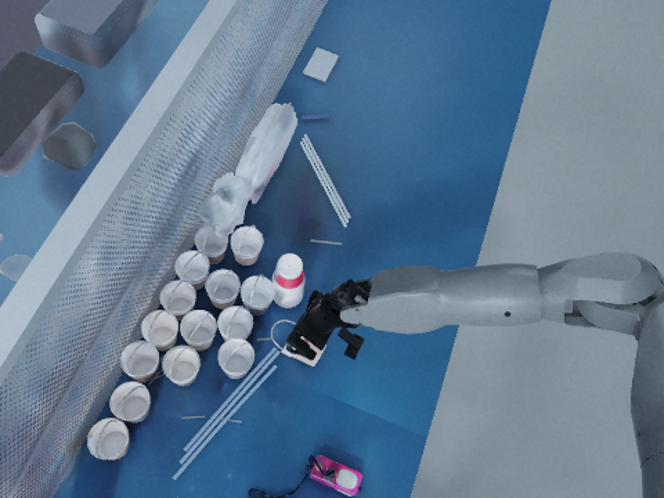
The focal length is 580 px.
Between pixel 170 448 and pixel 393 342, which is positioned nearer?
pixel 170 448

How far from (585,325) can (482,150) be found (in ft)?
2.65

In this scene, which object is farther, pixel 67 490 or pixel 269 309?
pixel 269 309

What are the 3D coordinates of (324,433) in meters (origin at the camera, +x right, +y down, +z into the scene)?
(-0.016, 0.384, 1.203)

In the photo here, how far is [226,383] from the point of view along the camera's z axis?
4.003 feet

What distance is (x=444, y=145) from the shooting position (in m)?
1.62

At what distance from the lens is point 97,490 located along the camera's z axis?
109.0 cm

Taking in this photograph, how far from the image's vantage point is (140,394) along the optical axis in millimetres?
1171

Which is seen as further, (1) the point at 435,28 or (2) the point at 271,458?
(1) the point at 435,28

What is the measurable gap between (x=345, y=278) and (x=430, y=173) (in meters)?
0.41

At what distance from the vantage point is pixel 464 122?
1.67m

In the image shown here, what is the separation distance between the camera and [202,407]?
46.86 inches

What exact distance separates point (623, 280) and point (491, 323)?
8.03 inches

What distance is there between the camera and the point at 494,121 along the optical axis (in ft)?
5.54

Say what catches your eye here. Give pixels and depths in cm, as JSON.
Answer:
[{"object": "white plastic wrap", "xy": [235, 190], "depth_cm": 130.1}, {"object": "handled container", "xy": [179, 365], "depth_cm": 121.7}]

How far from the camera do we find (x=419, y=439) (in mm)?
1228

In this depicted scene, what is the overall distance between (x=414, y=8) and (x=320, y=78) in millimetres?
461

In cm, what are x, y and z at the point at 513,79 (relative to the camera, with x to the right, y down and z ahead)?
(55.5, -51.7, 178.1)
